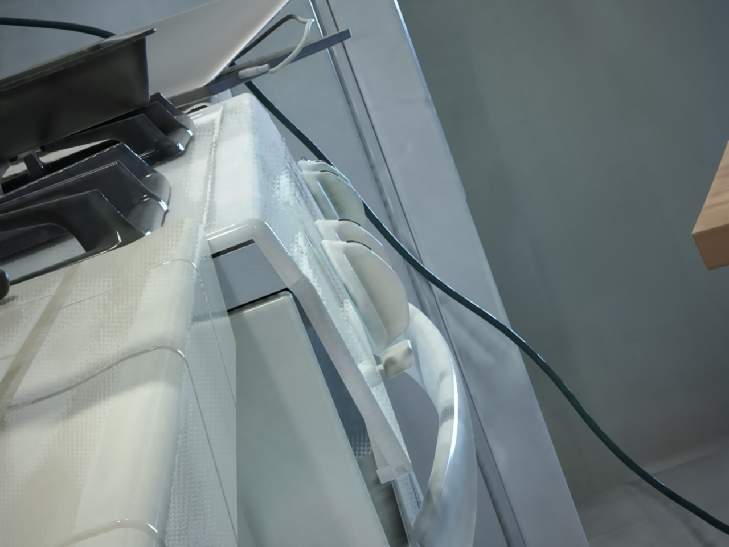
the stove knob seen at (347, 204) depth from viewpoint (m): 1.2
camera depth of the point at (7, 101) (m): 1.2
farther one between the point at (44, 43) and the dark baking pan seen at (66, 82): point at (44, 43)
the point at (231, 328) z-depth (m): 0.7
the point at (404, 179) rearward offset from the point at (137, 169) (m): 1.3
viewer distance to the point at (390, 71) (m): 2.3
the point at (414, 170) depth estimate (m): 2.3
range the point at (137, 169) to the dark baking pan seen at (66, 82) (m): 0.3
